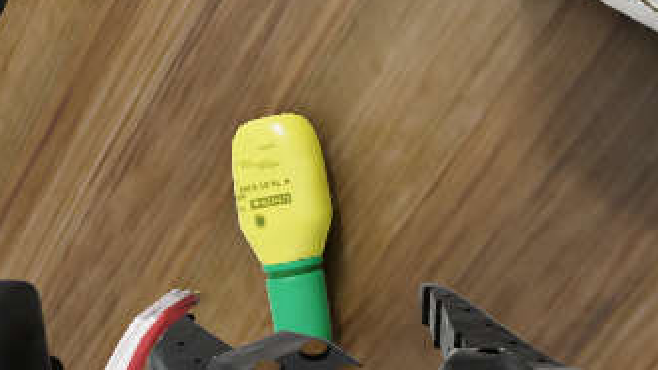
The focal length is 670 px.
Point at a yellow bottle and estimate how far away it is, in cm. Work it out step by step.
Position in the image: (272, 169)
Endpoints: (269, 116), (295, 274)
Span in pixels = sqrt((295 - 269)**2 + (274 - 116)**2) = 160 px
True span ~ 6.1 cm
Distance = focal length * true span / span in pixels = 670 * 6.1 / 160 = 25.5 cm
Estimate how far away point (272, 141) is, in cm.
25.5
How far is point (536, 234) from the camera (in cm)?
23.5
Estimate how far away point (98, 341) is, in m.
0.325
